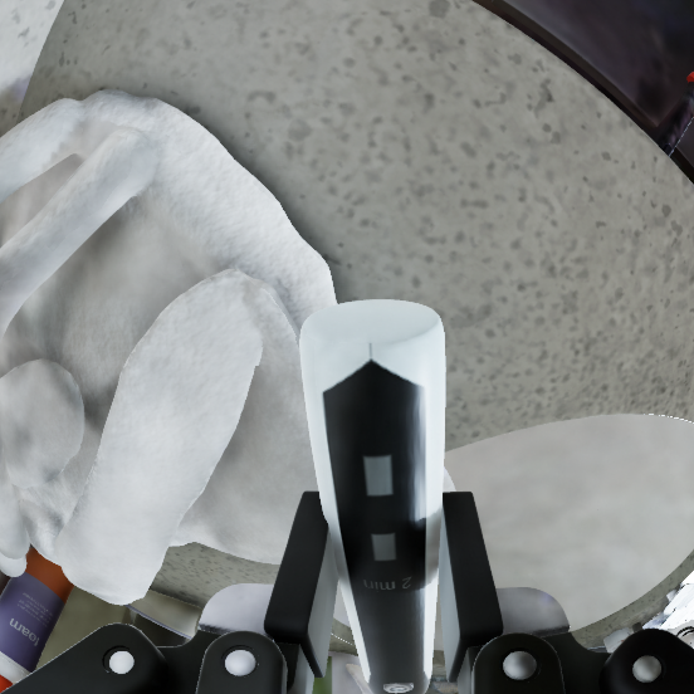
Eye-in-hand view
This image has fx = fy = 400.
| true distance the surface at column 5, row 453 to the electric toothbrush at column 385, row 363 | 0.247m |
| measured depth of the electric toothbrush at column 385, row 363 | 0.053m |
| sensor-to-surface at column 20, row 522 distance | 0.140m |
